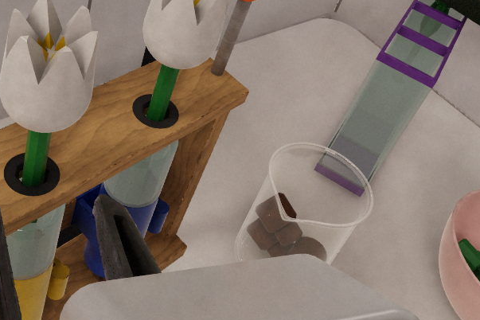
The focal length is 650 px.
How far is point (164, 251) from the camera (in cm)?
36.8
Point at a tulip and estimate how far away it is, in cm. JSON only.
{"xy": [56, 67], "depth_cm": 18.0}
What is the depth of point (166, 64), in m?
0.237
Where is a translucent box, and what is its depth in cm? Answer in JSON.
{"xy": [384, 99], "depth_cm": 55.1}
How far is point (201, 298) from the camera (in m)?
0.081
